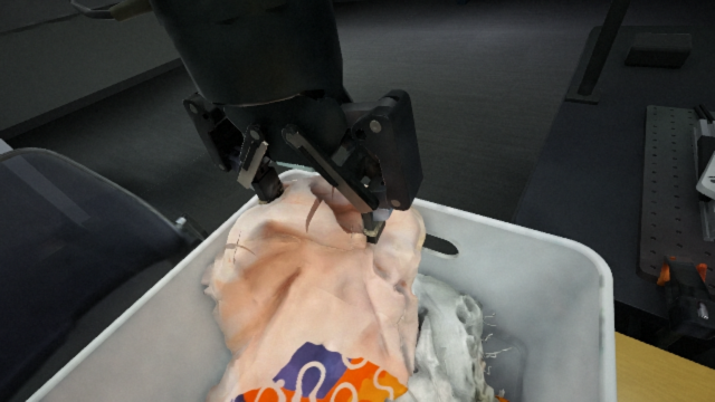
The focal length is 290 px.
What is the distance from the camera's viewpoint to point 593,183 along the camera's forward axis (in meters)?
0.476

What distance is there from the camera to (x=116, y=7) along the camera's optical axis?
0.147 m

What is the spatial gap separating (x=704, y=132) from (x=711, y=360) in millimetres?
632

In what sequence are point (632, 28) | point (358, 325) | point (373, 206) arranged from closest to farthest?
point (373, 206), point (358, 325), point (632, 28)

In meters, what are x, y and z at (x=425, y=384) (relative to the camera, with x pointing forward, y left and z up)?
(0.218, -0.051, -0.140)

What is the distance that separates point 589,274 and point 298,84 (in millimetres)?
217

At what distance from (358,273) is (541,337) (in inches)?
7.07

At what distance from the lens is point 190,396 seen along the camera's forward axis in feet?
0.892

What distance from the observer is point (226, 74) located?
0.377ft

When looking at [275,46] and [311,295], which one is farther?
[311,295]

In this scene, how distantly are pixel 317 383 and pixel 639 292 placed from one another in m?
0.391

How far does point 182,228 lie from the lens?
530mm

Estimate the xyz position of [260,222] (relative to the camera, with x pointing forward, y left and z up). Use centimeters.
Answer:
(20.4, 6.9, -1.6)

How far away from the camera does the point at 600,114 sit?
61.5 cm

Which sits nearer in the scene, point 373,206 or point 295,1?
point 295,1

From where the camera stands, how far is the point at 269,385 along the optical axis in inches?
7.66

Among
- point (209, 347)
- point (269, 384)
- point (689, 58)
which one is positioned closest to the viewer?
point (269, 384)

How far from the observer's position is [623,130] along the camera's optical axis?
565 mm

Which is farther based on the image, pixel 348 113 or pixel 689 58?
pixel 689 58

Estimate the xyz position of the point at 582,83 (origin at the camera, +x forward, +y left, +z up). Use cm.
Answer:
(65.2, -51.2, 26.8)

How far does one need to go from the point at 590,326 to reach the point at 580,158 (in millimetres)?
472

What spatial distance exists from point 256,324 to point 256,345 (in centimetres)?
2.2

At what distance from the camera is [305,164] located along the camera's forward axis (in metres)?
0.172
